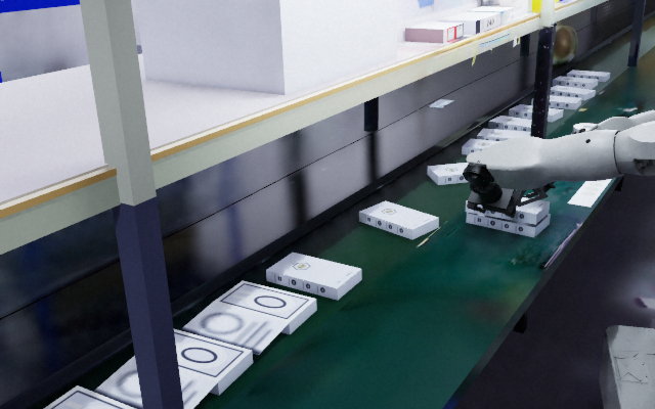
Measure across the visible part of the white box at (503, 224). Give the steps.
Actual size ≈ 18.6 cm
Edges: (475, 224), (547, 225)
Size in pixels = √((547 − 475)² + (225 − 224)²) = 72 px
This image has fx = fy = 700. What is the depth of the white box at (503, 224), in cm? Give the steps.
Distance = focal length × actual size ÷ size in pixels = 700 × 18.6 ÷ 72 = 180.8 cm
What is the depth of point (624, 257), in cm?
329.6
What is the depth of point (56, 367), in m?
1.314
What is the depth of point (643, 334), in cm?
220.9
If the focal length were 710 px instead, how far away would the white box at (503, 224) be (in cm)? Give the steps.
Distance = focal length × actual size ÷ size in pixels = 710 × 18.6 ÷ 72 = 183.4 cm
